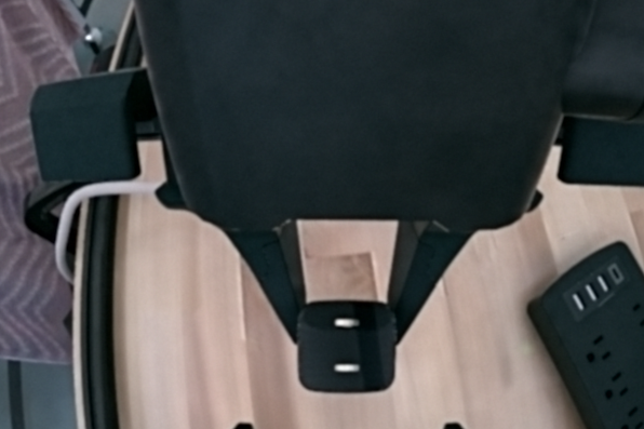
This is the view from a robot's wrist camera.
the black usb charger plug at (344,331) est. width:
3 cm
